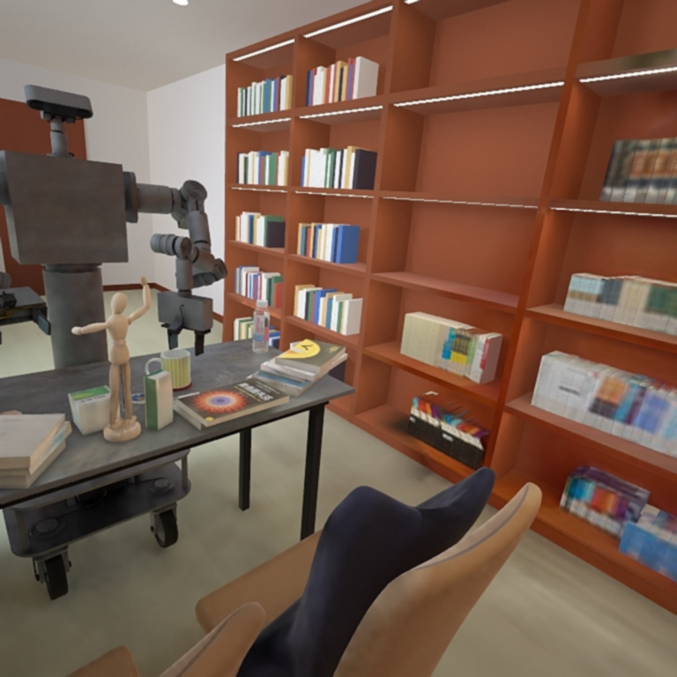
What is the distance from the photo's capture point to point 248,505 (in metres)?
1.835

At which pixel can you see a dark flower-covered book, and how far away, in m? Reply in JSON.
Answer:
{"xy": [218, 402], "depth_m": 1.062}

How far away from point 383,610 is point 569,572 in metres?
1.570

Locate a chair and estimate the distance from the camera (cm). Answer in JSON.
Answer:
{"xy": [409, 607], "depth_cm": 48.7}

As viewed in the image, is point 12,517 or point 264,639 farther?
point 12,517

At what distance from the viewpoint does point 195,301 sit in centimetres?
112.0

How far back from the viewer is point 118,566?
59.32 inches

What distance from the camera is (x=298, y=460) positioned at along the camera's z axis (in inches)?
87.44

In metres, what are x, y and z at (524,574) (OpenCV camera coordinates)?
(0.714, 0.908, 1.627)

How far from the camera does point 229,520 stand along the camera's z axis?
1.767 metres

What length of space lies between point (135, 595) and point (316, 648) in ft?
3.669

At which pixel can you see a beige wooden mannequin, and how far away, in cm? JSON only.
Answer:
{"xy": [112, 323], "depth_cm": 88.1}

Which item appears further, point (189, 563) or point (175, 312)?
point (189, 563)

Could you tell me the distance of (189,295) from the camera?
3.759 feet

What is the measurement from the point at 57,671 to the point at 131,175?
143.0cm

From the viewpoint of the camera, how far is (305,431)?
251.2 cm

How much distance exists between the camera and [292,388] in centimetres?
123.4

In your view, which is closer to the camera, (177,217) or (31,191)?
(31,191)

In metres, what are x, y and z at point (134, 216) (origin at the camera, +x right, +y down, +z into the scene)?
(-0.642, -0.384, 1.329)

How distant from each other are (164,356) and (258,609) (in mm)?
913
